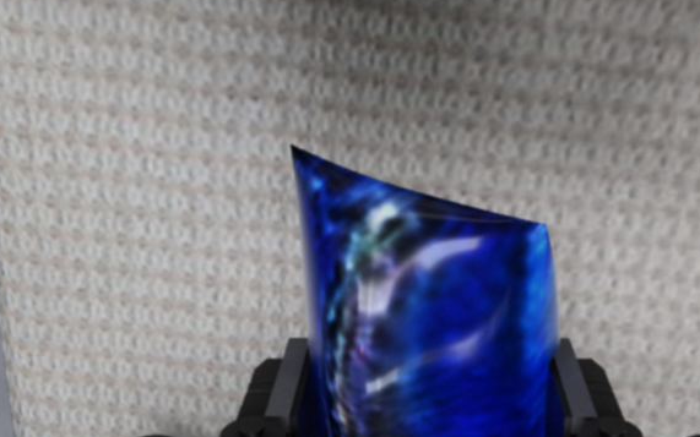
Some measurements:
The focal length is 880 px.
**How far does pixel x=305, y=185 lie from the point of view of this shot? (in m) Tell me briefly.**
Pixel x=305, y=185 sits 0.186 meters from the camera.

**How far does pixel x=487, y=253 lie from the point of view of this shot? (in m) Tell me briefly.**
Pixel x=487, y=253 sits 0.176 meters from the camera.

**How far does pixel x=482, y=233 lie from the point of view of this shot? (in m) Tell me briefly.**
Pixel x=482, y=233 sits 0.176 meters from the camera.

**How far does pixel x=488, y=247 lie from the point of view of this shot? (in m) Tell me briefly.**
Pixel x=488, y=247 sits 0.176 meters from the camera.

**How far does pixel x=258, y=430 lie from the point of view of this shot? (in m) Tell me briefly.**
Pixel x=258, y=430 sits 0.169 meters from the camera.

**How far does pixel x=505, y=304 lie from the point of view of this shot? (in m) Tell me briefly.**
Pixel x=505, y=304 sits 0.179 meters from the camera.

